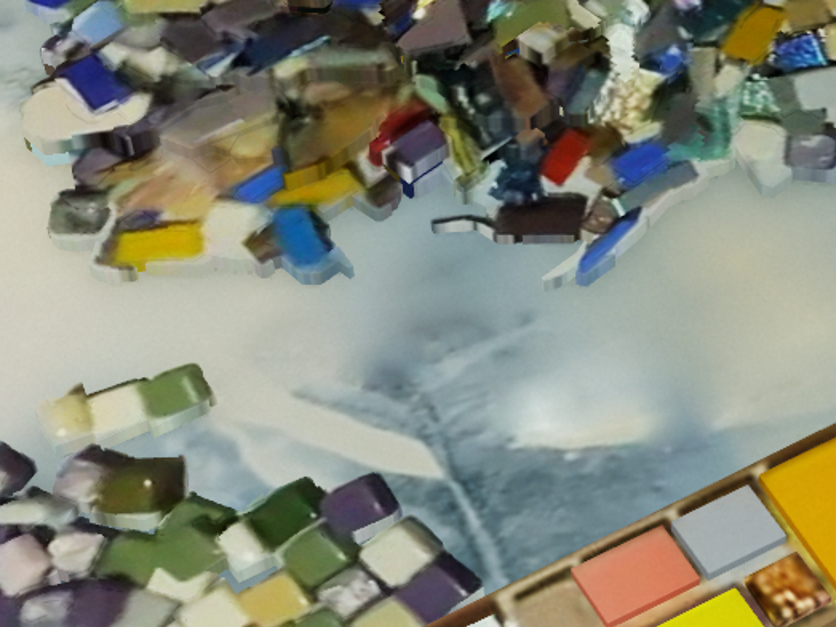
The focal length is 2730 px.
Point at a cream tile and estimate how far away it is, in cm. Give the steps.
Pixel: (64, 434)
Edge pixels: (43, 432), (87, 412)
Size in the image = sqrt((87 - 43)^2 + (432 - 412)^2) = 48 px
Actual size ≈ 1.1 cm
Depth = focal length * actual size / size in the image = 2730 * 1.1 / 48 = 62.6 cm
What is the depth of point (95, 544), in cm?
59.2
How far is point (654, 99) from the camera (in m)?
0.65
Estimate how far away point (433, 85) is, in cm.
65.6
